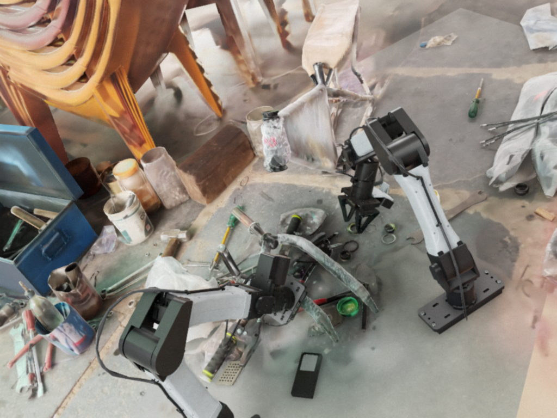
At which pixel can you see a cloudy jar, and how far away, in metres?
(156, 158), 1.838 metres

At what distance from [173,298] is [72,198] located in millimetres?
977

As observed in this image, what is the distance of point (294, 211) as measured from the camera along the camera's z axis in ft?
5.384

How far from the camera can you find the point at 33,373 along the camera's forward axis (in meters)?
1.466

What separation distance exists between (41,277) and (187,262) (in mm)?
457

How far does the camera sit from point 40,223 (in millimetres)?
1812

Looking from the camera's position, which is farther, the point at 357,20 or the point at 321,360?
the point at 357,20

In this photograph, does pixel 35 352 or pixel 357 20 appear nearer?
pixel 35 352

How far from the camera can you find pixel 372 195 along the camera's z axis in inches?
58.33

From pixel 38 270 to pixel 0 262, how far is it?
0.109 m

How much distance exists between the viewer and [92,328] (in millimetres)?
1529

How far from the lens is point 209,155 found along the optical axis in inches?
71.26

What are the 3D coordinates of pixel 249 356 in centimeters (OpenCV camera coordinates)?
(-6.9, 34.7, 129.1)

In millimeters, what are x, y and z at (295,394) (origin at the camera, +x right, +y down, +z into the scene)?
(36, 407, 1204)

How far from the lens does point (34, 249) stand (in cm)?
164.3

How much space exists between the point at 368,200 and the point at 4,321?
1.151 m

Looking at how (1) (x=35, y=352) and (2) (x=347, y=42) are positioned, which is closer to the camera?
(1) (x=35, y=352)

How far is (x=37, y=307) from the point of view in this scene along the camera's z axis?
4.687 ft
